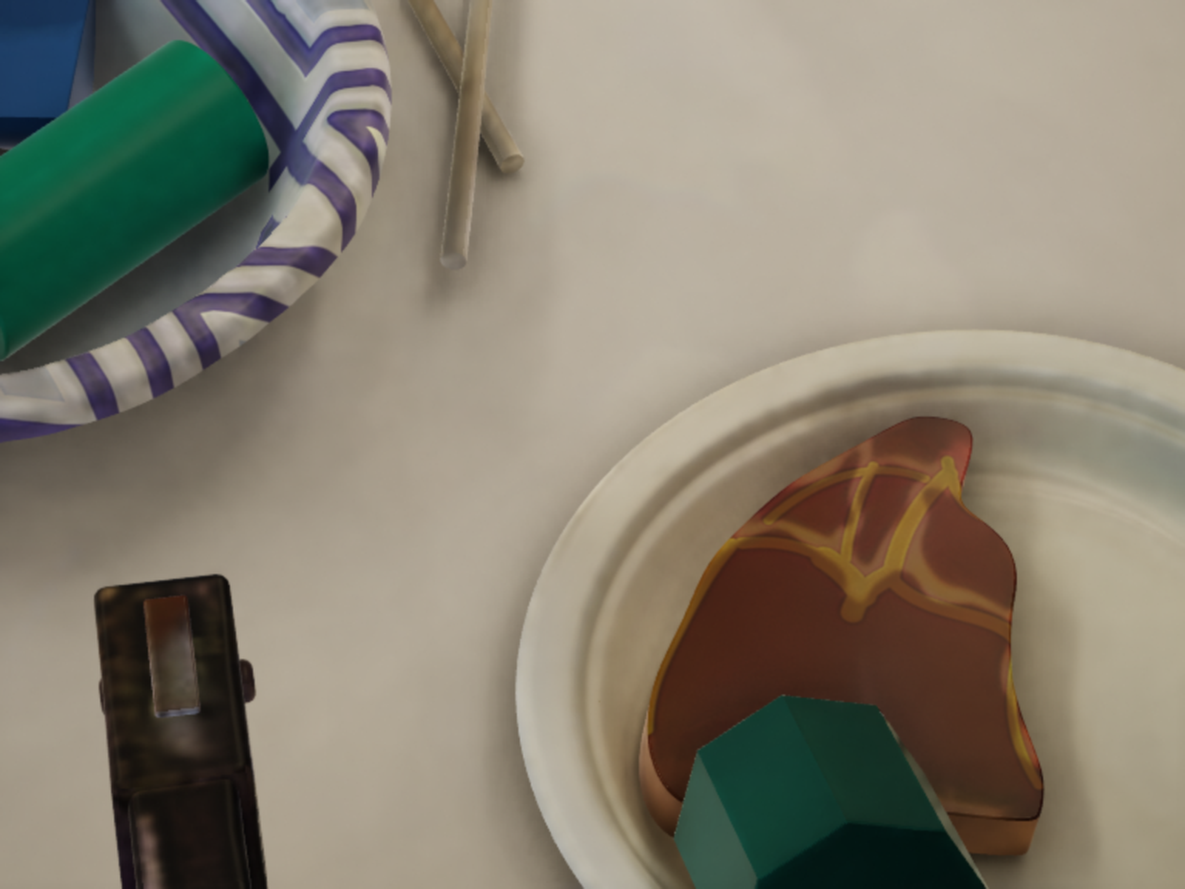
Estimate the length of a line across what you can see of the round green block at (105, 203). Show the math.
Real size ≈ 2.9 cm
Endpoints: (49, 123), (145, 260)
Apparent size = sqrt((145 - 49)^2 + (260 - 123)^2) = 167 px
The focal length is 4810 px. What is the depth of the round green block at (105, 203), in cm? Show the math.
Depth = focal length * real size / apparent size = 4810 * 2.9 / 167 = 83.5 cm
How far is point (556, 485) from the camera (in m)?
0.817
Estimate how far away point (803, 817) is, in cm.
71.0
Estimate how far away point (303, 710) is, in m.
0.788
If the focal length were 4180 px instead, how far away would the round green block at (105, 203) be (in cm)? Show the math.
Depth = focal length * real size / apparent size = 4180 * 2.9 / 167 = 72.6 cm
